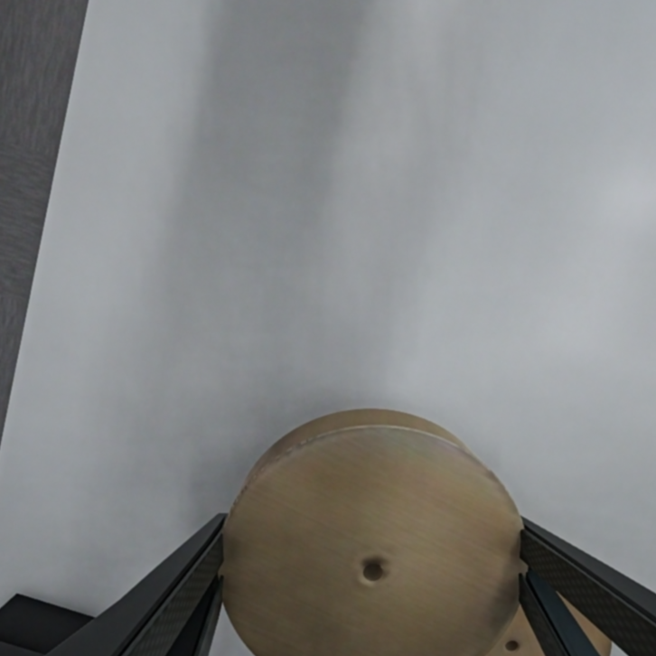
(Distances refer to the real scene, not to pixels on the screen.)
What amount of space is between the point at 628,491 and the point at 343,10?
0.245 metres

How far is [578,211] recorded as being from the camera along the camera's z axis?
102 mm

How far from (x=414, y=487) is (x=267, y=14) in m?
0.179

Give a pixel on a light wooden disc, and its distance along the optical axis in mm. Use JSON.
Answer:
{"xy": [316, 561], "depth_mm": 68}

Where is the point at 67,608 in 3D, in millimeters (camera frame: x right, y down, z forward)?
(-134, 145, 123)

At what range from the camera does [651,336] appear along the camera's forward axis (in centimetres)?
10.6

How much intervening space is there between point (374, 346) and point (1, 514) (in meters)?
0.202

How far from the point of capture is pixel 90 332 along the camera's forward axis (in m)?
0.111

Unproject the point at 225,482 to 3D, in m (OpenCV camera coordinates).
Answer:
(-0.049, 0.075, 0.116)

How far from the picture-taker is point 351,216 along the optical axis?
0.104 m

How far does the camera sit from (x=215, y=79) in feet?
0.332

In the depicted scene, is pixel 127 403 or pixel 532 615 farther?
pixel 127 403

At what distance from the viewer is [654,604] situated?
44 mm

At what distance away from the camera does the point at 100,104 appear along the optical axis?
0.337 ft

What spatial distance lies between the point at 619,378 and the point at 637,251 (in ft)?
0.183

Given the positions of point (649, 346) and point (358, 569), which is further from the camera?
point (649, 346)

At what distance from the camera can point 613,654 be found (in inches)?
4.69
